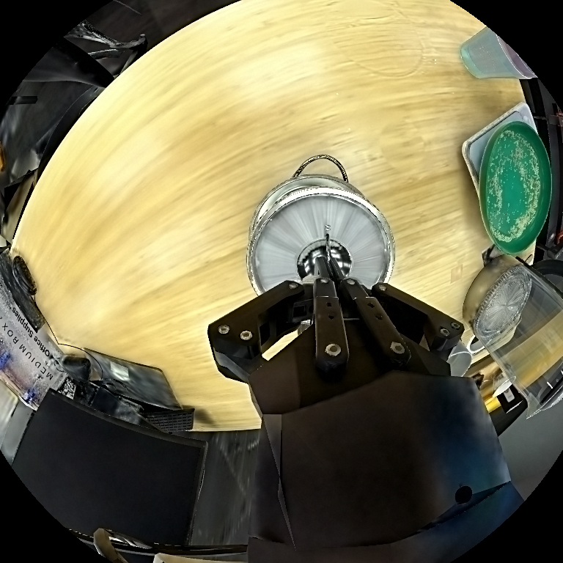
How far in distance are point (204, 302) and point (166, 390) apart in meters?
0.30

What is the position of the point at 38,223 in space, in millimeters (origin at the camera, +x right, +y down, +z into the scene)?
(-460, -109, 238)

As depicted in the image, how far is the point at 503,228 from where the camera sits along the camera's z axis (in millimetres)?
202

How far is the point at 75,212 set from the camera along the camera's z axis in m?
0.23

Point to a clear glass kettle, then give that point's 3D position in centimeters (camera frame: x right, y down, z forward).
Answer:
(524, 301), at (32.8, 2.7, 17.6)

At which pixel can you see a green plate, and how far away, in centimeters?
[530,237], 18.7 centimeters

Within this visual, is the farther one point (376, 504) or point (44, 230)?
point (44, 230)

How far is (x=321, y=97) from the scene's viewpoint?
0.17 metres

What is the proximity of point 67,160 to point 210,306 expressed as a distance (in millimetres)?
330

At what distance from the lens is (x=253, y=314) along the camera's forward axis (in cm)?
9.9

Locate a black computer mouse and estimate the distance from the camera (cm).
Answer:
[29, 284], 28.7 cm

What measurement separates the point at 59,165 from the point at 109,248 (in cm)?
17.4

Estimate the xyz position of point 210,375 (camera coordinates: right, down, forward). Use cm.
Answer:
(-13.9, 18.3, 39.8)

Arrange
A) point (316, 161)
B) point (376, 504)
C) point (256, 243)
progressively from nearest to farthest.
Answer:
point (376, 504) → point (256, 243) → point (316, 161)

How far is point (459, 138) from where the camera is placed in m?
0.18

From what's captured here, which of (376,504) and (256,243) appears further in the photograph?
(256,243)

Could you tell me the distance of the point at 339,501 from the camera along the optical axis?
0.03 m

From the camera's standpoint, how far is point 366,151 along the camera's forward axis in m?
0.20

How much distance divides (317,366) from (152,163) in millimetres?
272

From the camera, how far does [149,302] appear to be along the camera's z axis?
1.026 feet
